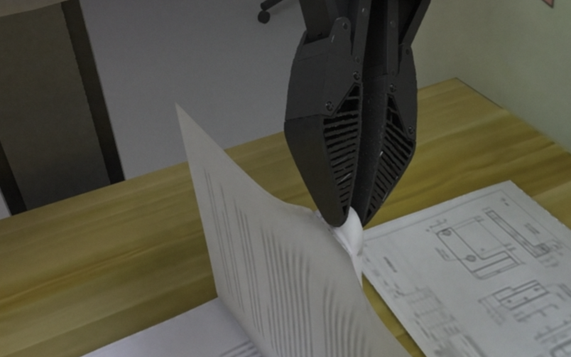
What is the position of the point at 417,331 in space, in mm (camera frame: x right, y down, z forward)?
(112, 130, 527)

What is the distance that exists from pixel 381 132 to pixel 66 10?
464 millimetres

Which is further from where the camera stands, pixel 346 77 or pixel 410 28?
pixel 410 28

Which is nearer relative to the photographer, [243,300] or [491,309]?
[243,300]

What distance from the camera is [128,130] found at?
2.126 metres

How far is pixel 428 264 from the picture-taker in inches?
23.04

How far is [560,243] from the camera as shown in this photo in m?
0.601

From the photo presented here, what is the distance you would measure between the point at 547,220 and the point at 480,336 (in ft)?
0.567

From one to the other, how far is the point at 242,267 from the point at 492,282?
0.828 feet

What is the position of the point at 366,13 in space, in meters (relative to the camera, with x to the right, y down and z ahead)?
(0.040, -0.081, 0.301)

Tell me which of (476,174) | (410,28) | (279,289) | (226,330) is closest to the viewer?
(410,28)

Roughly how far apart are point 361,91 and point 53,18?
1.506 ft

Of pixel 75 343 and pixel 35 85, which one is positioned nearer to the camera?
pixel 75 343

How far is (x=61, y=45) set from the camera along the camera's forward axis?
0.658m

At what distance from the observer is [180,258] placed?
0.609 meters

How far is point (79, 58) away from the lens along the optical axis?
677 mm

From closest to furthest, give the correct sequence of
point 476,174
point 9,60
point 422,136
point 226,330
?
point 226,330, point 9,60, point 476,174, point 422,136

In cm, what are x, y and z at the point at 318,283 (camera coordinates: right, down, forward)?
(1.8, 5.7, 33.7)

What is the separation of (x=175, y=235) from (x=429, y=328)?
0.879ft

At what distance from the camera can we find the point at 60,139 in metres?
0.718

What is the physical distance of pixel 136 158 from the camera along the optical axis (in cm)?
199.4

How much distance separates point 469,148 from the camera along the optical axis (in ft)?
2.401

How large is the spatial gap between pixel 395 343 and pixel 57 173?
0.581 metres
